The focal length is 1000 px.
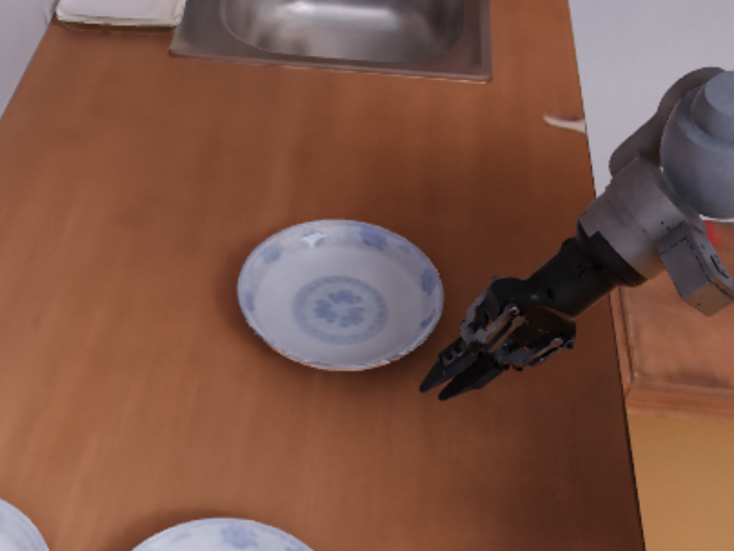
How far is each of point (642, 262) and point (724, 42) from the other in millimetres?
1493

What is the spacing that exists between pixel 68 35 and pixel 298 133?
372 millimetres

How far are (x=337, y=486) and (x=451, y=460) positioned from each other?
0.352 feet

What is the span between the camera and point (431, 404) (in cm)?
93.7

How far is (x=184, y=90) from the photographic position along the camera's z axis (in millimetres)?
1265

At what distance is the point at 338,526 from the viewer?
0.83 metres

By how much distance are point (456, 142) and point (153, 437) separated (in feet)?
1.80

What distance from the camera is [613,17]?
2.05 metres

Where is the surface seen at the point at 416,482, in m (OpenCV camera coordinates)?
(0.044, 0.182, 0.873)

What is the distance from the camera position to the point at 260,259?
101.2 centimetres

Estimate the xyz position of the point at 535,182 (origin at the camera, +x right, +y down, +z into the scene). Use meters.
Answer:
(0.192, -0.106, 1.182)

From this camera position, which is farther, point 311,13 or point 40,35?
point 311,13

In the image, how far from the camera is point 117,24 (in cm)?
132.2

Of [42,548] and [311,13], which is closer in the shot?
[42,548]

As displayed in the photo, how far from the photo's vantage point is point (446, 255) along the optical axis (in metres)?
1.08

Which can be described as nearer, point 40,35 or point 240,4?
point 40,35

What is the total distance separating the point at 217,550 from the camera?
0.78 meters
